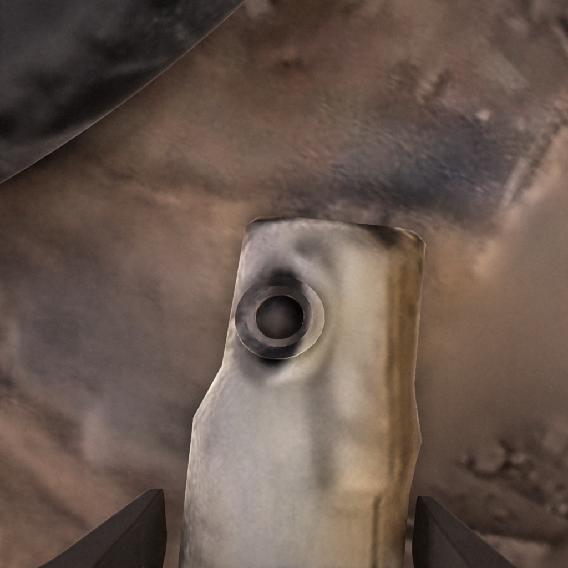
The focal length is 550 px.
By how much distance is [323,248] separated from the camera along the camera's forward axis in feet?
0.320

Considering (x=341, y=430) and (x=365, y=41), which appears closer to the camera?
(x=341, y=430)

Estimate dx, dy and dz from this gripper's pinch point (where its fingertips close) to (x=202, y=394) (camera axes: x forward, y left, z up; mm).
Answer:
(30, 22, 19)

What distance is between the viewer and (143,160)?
0.137 metres

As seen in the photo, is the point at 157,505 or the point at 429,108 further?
the point at 429,108

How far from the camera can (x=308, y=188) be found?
0.451ft

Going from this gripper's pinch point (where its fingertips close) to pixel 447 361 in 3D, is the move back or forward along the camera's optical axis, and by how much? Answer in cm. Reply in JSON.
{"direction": "forward", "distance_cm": 2.9}

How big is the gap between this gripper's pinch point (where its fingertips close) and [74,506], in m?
0.065

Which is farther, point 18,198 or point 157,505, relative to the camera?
point 18,198

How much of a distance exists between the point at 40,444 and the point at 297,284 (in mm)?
91

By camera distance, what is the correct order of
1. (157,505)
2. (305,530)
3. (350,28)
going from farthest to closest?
(350,28) → (157,505) → (305,530)

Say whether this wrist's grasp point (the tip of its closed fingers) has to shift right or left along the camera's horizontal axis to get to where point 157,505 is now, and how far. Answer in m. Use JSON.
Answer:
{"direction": "left", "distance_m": 0.025}

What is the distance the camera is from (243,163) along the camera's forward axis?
13.7 cm

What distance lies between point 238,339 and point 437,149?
7.6 cm

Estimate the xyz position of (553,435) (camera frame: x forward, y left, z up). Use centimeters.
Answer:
(14.3, -7.0, -4.0)

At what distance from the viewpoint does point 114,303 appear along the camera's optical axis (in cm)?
14.0

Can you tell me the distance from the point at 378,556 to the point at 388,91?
105mm

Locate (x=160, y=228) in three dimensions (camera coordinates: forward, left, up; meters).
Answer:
(0.139, 0.031, 0.014)

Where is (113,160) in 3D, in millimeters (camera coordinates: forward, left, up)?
(137, 42, 31)

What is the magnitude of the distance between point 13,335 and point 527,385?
133 mm

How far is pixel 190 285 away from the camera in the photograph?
140mm

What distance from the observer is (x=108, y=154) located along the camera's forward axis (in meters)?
0.136

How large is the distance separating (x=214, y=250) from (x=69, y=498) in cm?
7.5

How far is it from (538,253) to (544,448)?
51 millimetres

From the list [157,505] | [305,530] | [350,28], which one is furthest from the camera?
[350,28]

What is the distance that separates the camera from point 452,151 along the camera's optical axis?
0.138 metres

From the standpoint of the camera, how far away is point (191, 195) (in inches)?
5.45
